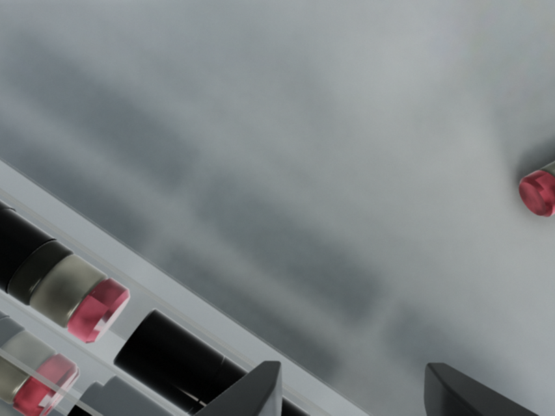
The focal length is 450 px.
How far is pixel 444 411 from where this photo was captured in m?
0.086

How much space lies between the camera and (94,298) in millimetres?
122

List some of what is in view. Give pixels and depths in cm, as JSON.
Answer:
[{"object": "black lipstick", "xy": [159, 340], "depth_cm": 12.4}]

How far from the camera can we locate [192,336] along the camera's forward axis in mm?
131

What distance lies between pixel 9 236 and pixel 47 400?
0.047m

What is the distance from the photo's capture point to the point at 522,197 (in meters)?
0.179

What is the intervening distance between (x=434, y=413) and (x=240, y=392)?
4.1cm

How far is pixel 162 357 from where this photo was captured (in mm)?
123

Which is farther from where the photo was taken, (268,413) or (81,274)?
(81,274)

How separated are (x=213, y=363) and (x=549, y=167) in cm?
14.2

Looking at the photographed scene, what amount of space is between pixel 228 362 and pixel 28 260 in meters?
0.060

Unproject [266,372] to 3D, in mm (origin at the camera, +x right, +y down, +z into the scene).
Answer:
(-2, 34, 94)

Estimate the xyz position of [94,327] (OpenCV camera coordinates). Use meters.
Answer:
(-0.048, 0.031, 0.121)

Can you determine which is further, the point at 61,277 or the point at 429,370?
the point at 61,277

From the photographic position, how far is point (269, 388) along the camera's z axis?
0.085 meters

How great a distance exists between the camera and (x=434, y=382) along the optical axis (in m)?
0.092

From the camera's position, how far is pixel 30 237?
12.3 cm
